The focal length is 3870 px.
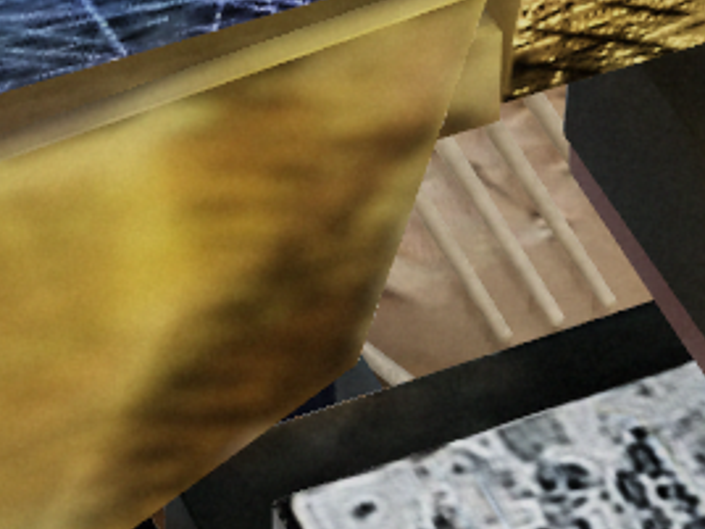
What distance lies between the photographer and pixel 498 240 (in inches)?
35.01

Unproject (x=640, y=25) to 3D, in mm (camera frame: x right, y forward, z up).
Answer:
(27, 368, 23)

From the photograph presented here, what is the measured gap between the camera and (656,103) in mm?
465

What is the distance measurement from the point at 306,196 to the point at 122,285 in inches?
0.76

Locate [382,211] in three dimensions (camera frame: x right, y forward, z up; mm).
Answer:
(3, 369, 5)

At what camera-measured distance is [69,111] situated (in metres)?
0.35

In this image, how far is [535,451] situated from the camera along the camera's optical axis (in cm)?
55.6

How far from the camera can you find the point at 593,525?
0.55m

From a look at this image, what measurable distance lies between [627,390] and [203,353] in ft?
0.65

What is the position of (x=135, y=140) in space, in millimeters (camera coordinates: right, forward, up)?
(-20, 349, 11)

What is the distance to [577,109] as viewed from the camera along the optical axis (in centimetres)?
48.9

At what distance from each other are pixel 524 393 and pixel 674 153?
0.14 meters

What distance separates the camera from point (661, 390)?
564 millimetres

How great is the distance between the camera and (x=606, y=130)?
48.2cm

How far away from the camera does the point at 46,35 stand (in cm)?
33.9
